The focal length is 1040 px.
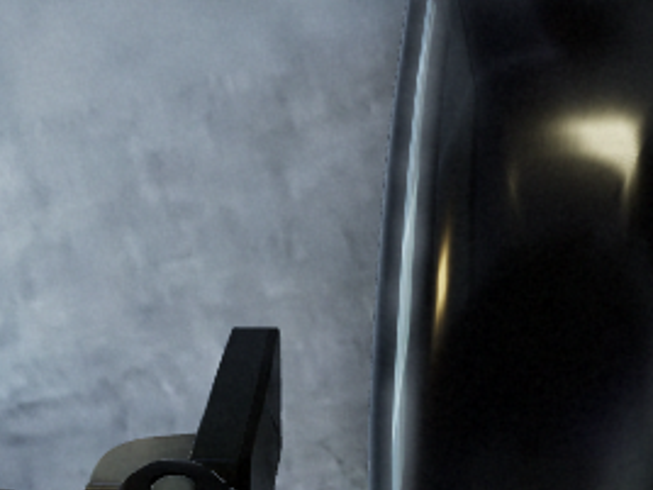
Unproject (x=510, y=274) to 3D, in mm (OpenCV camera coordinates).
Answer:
(33, 5, 188)

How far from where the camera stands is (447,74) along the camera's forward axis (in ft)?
0.586

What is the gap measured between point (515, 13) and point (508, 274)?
4.7 centimetres

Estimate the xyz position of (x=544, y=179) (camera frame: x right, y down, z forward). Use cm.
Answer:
(3.8, -1.2, 18.1)

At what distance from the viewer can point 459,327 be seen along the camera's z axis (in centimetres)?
19.2

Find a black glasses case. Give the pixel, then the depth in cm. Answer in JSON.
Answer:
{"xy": [544, 471], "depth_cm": 20.3}

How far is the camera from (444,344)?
19.4 centimetres

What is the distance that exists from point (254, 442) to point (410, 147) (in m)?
0.078

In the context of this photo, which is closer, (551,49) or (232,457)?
(232,457)

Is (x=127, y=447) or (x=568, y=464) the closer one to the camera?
(x=127, y=447)

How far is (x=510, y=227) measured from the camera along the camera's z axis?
0.185 meters

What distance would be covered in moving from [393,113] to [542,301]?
4.4 cm

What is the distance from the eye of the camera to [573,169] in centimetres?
18.0

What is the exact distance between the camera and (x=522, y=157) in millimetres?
180

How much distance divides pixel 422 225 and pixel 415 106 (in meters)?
0.022

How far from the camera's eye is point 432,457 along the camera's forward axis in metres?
0.204

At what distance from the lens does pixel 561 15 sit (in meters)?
0.173

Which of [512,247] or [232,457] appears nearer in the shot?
[232,457]
